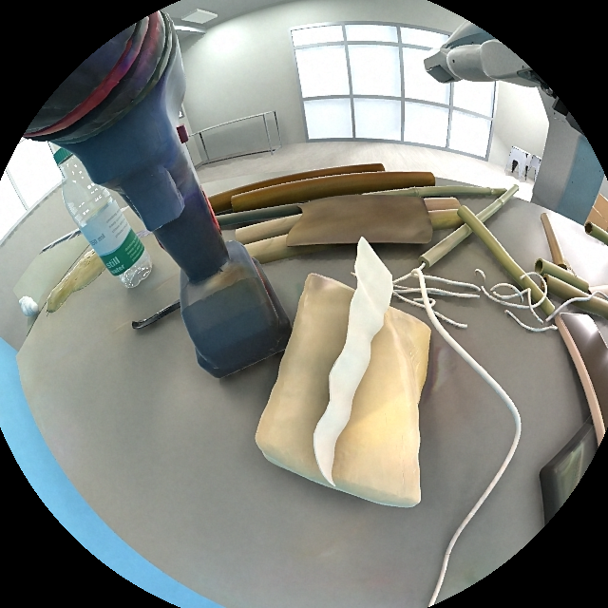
- The cleaver @ column 375, row 218 closer than 100mm to the lens? (yes/no)
- no
- distance from camera to the long pale bamboo stick @ column 443, row 248? Give it in millimeters.
- 205mm
- Checking: how far is the clear water bottle @ column 88, row 204 from my camera right now? Give it in millimeters.
- 154mm
- Out of the spot at pixel column 399, row 274 and the cordless drill @ column 131, row 144, which one is the farther away?
- the spot at pixel column 399, row 274
- Depth reading at the spot at pixel column 158, row 335? Give it in millimeters.
- 201mm
- I want to know how far the cordless drill @ column 131, row 144 is from the long pale bamboo stick @ column 443, row 248. Give it in millimeters.
- 258mm
